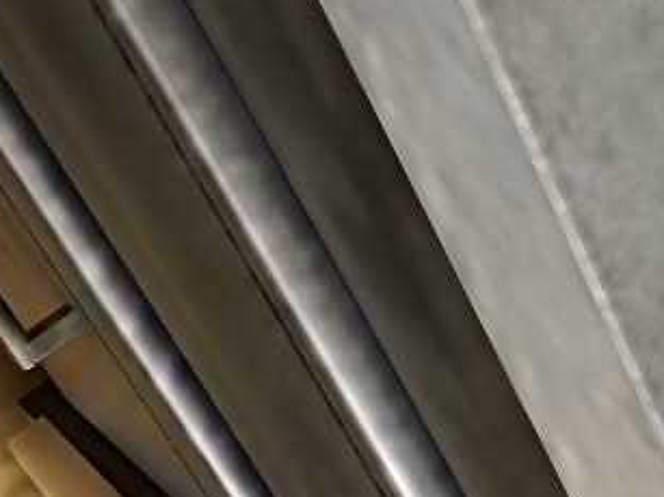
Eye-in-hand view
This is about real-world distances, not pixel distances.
How far off is the spot at pixel x=180, y=52 from the spot at pixel x=522, y=70?
3.0 in
What's the distance to the spot at pixel x=180, y=52 from the camera position?
9.1 in
Depth difference? the spot at pixel x=381, y=372 vs. the spot at pixel x=448, y=61.
3.4 in
I'd like the distance from the camera to the spot at pixel x=500, y=374.
11.3 in
what depth is the spot at pixel x=496, y=372 at
11.3 in
The spot at pixel x=522, y=70 or the spot at pixel x=1, y=81: which one is farther away from the camera?
The spot at pixel x=1, y=81
